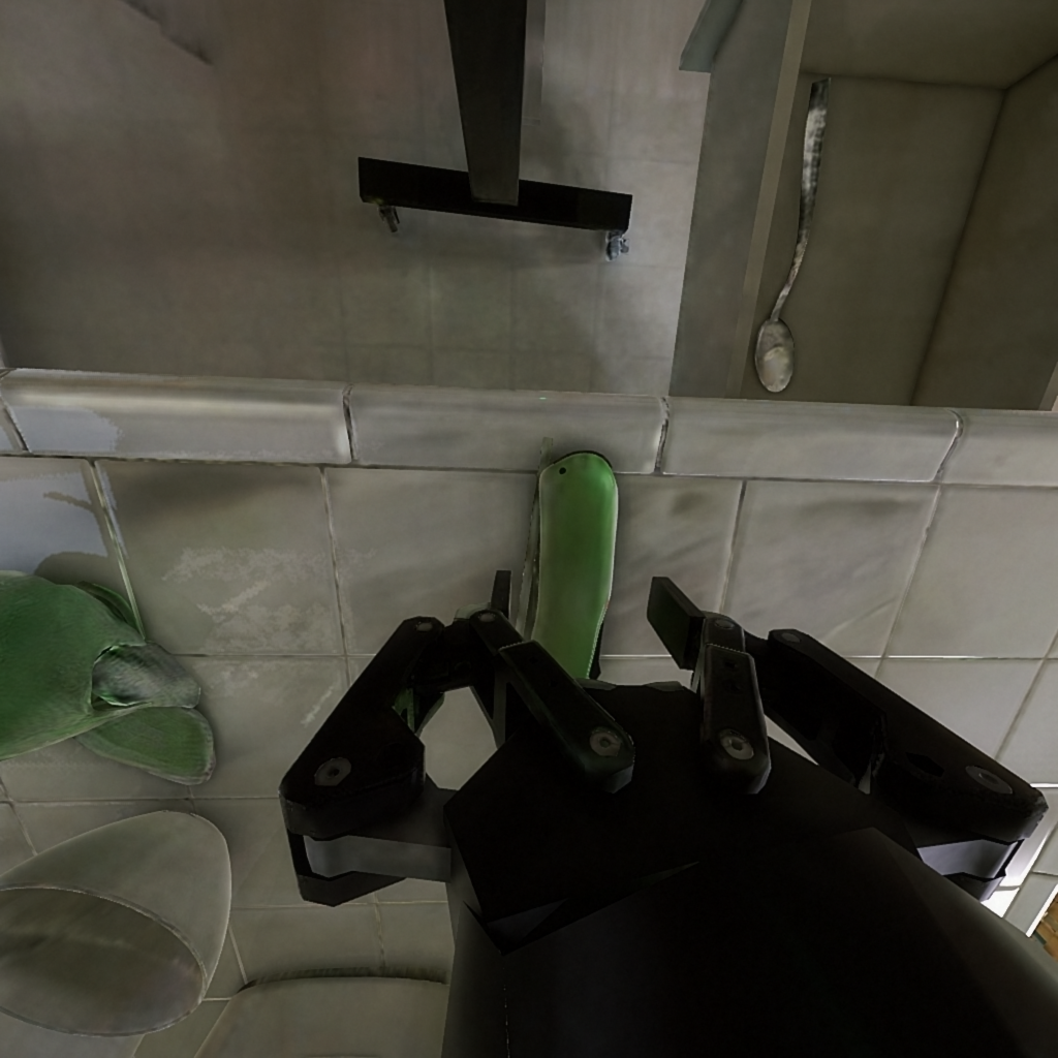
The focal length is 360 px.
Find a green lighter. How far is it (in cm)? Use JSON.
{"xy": [565, 613], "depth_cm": 19.0}
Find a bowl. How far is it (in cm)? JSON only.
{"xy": [86, 944], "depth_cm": 22.5}
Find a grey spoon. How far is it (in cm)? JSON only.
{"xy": [774, 363], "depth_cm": 35.0}
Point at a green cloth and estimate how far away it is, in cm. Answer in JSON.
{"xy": [45, 620], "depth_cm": 17.3}
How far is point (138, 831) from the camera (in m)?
0.208
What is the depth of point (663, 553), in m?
0.205
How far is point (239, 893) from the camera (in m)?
0.267
